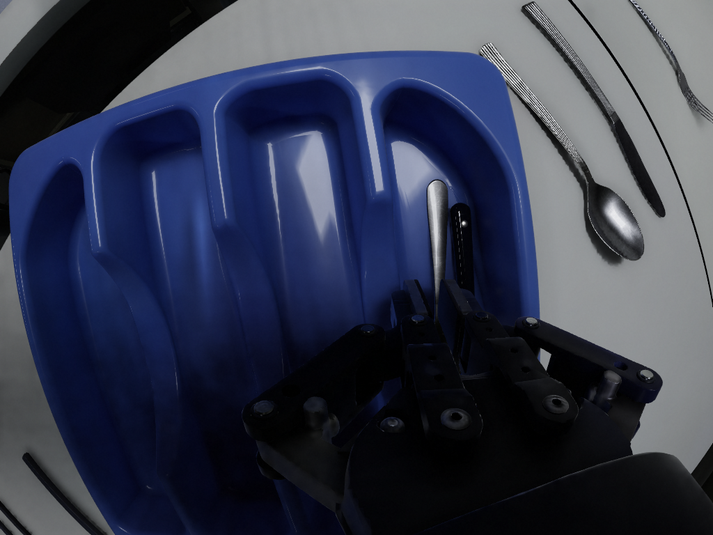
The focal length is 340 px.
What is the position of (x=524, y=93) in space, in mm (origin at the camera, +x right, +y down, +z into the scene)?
(111, -114, 185)

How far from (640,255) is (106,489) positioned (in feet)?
1.309

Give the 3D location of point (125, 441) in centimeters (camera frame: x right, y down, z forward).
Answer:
(-16.4, 12.3, 18.0)

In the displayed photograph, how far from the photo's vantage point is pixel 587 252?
0.663 ft

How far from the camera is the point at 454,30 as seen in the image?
0.181 meters

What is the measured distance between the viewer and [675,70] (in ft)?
0.662

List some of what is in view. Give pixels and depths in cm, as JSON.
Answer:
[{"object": "ribbed knife", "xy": [651, 194], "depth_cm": 20.3}, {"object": "black-handled spoon", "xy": [461, 211], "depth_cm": 17.9}, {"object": "silver fork", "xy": [682, 80], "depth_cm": 20.0}, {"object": "silver spoon", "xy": [599, 201], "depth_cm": 19.9}]

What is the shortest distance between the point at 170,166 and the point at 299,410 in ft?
0.523

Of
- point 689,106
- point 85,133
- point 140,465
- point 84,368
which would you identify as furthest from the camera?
point 689,106

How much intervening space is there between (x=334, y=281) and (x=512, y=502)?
15.7 cm

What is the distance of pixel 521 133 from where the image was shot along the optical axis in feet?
0.625

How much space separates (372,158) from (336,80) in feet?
0.129

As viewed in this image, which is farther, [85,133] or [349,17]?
[349,17]

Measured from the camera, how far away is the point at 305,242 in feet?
0.592

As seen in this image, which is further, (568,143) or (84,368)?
(568,143)

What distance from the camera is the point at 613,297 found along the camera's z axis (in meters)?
0.208

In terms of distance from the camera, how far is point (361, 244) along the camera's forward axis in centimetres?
16.5

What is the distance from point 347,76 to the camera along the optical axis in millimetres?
131
